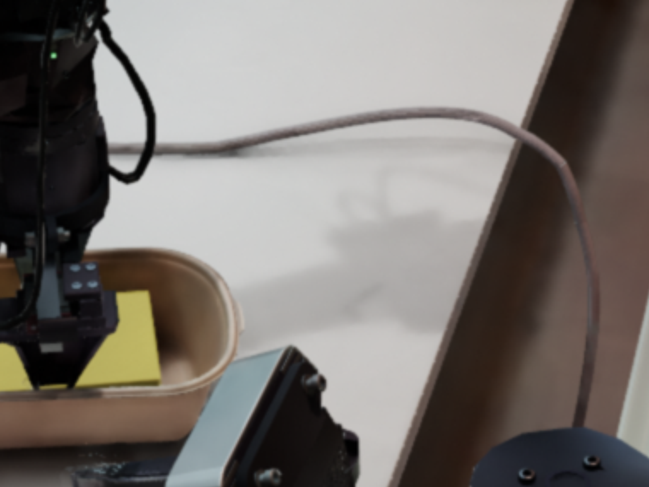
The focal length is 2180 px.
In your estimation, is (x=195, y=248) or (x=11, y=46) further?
(x=195, y=248)

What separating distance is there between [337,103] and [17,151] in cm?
39.1

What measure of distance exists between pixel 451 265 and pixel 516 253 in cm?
129.3

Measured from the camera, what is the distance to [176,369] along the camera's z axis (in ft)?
3.60

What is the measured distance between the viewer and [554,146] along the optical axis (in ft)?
8.72

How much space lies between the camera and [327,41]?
53.95 inches

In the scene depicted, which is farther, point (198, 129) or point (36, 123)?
point (198, 129)

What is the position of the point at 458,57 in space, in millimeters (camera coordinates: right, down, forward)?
(84, -116, 1365)

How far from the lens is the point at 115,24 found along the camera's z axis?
4.496 feet

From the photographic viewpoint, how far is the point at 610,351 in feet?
7.68

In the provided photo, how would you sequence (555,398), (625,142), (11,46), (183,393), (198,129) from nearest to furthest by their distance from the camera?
(11,46) → (183,393) → (198,129) → (555,398) → (625,142)

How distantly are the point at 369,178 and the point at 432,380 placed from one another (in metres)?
0.16

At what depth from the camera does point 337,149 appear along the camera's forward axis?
4.175ft

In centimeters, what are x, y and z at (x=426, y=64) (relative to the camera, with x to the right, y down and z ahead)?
(6.3, -11.1, 135.6)

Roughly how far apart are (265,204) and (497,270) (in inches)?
48.93

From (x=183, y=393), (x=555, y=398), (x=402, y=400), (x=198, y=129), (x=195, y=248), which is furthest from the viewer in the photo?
(x=555, y=398)

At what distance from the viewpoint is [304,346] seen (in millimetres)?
1123

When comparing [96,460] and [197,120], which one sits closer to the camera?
[96,460]

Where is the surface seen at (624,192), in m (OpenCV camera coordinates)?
(0.354, -0.061, 2.587)

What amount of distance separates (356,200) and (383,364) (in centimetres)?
14.5

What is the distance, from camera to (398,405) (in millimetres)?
1090

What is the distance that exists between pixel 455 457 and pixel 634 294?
14.03 inches

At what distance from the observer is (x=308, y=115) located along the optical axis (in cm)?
130.0
